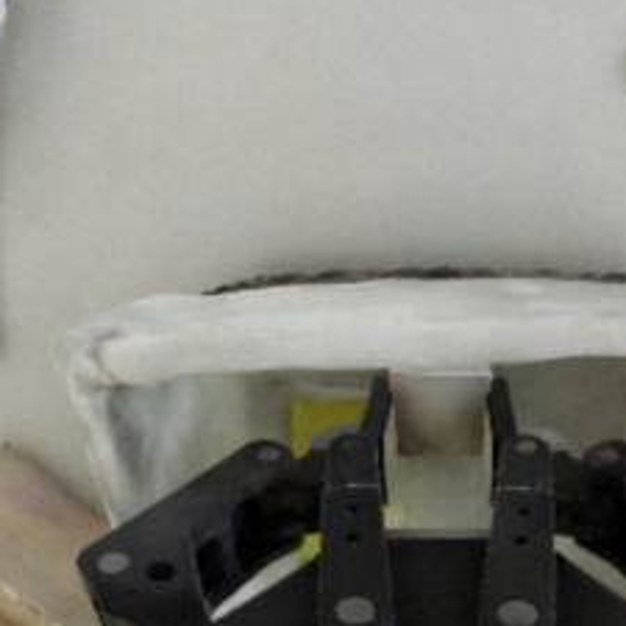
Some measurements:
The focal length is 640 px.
[request] Which one is closer up, point x=118, y=293 or point x=624, y=221?
[reply] point x=624, y=221
[request] For this image, determine the depth of point x=530, y=504.
[reply] ~0.116m
[request] Looking at this photo, is point x=279, y=307 farther from the camera than point x=460, y=399? Return a boolean.
[reply] false
[request] In this picture, how far from the camera is point x=602, y=410?
[reply] ~0.210m
[request] distance from camera to point x=68, y=196?
[reply] ~0.228m
[request] Could you tell me how far apart point x=68, y=196 and point x=602, y=410 really are?
[reply] ~0.209m
